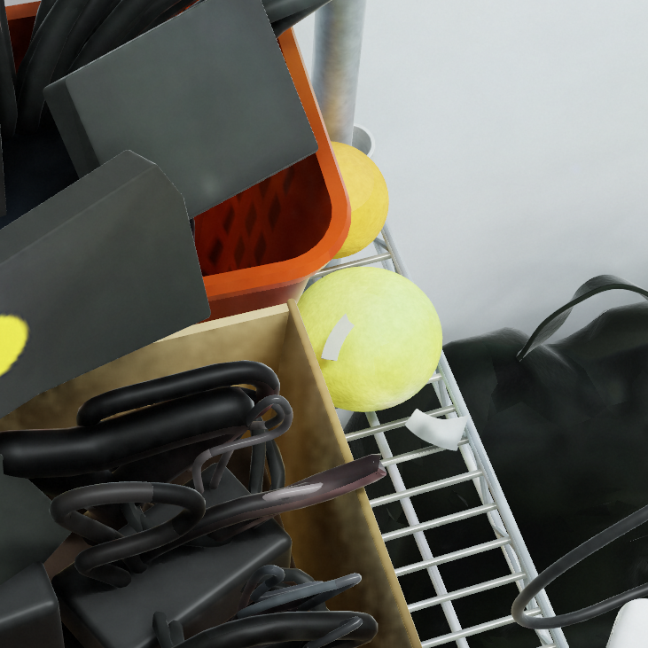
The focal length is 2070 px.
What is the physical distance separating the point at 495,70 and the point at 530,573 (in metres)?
0.38

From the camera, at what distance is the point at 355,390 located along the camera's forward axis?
104.1cm

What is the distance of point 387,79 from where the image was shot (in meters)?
1.25

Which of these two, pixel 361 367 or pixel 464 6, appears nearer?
pixel 361 367

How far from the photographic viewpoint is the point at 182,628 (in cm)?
81.9

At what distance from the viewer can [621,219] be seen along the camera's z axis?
4.921ft

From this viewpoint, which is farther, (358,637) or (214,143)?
(214,143)

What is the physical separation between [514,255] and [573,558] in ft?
2.43

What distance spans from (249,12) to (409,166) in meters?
0.48

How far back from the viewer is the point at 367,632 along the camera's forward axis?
786 mm

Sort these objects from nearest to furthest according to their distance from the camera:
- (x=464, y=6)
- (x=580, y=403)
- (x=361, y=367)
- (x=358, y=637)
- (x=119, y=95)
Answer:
1. (x=358, y=637)
2. (x=119, y=95)
3. (x=361, y=367)
4. (x=464, y=6)
5. (x=580, y=403)

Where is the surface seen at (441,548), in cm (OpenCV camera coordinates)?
(8.7, 16.6, 153.9)

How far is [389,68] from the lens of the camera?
123.8 centimetres

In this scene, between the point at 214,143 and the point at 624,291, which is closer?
the point at 214,143

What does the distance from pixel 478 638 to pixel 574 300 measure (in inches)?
12.04

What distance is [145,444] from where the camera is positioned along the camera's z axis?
795 millimetres

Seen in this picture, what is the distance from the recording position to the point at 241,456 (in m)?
0.90

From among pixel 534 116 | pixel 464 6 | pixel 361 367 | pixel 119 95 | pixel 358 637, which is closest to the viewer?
pixel 358 637

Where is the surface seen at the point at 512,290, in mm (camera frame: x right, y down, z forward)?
(139, -25, 1530)

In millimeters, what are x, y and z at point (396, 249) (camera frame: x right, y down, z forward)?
(39, -40, 1126)

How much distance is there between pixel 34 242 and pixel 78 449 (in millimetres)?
87

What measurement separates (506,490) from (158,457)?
28.86 inches

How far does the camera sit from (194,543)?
835 millimetres
